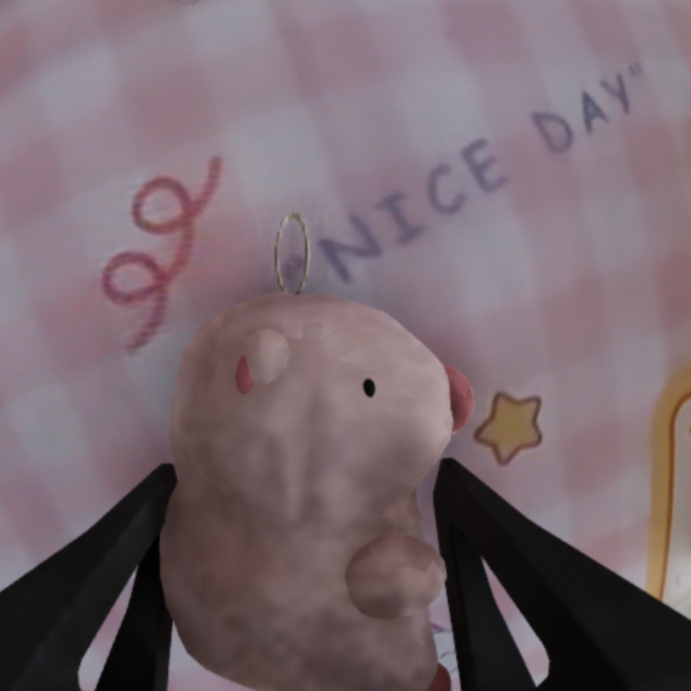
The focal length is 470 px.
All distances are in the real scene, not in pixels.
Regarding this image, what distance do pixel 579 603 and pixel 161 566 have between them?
0.271ft

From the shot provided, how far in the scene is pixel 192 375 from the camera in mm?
84

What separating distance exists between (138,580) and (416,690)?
0.215 ft

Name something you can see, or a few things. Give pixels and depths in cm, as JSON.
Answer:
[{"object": "pink plush toy", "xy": [339, 536], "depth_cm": 7.9}]

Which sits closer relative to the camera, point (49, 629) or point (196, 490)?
point (49, 629)

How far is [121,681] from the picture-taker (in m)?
0.07

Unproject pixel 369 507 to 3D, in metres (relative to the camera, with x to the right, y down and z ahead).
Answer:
(0.004, 0.028, 0.079)

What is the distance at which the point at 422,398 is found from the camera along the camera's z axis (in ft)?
0.28

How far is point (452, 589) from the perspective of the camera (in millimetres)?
95

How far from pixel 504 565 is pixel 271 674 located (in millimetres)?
50

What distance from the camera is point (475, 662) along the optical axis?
0.08m

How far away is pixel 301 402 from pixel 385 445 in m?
0.02

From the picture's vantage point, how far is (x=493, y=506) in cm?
8.2

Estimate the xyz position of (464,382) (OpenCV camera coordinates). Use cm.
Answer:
(2.6, 0.8, 10.2)

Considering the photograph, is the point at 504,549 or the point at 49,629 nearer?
the point at 49,629

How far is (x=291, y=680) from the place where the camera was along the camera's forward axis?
0.08m

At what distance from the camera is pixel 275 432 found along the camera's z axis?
0.07 m
